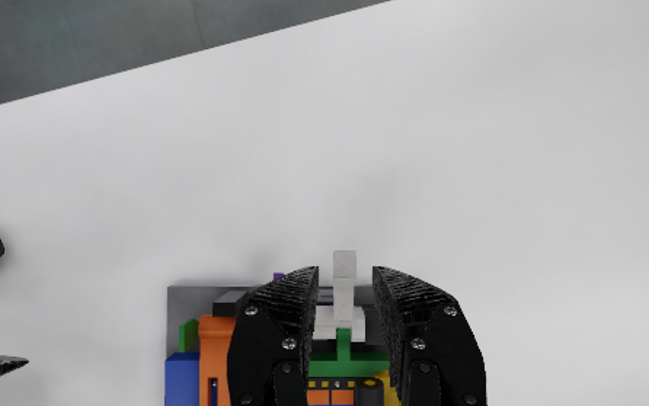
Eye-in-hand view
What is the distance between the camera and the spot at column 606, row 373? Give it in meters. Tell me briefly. Somewhere near 0.363 meters.
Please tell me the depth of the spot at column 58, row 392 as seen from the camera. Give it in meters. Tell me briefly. 0.377 meters from the camera.
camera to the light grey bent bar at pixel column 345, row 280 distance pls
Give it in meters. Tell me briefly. 0.196 meters or so.
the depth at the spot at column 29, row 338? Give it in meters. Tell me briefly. Roughly 0.379 meters.
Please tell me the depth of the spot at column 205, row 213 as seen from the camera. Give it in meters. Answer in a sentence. It's roughly 0.380 meters from the lens.
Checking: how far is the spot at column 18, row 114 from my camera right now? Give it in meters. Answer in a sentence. The depth is 0.389 meters.
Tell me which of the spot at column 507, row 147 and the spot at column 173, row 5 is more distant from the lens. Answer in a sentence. It's the spot at column 173, row 5.
